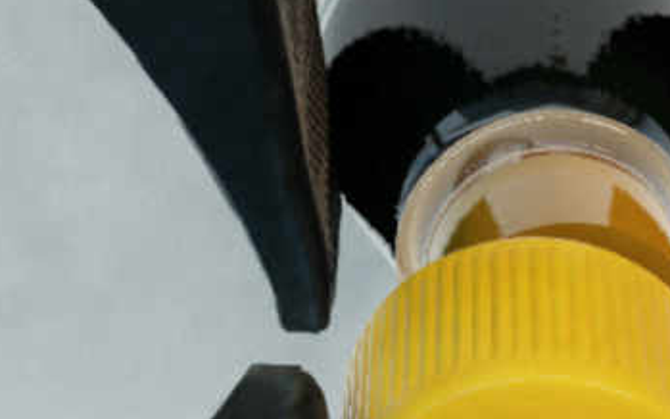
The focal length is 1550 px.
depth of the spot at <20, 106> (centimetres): 28.1
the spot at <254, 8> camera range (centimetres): 14.8
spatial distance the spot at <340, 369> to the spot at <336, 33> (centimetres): 13.4
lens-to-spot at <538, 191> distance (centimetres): 14.2
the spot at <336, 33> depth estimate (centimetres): 19.1
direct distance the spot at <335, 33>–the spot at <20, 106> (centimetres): 10.6
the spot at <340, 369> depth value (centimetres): 31.3
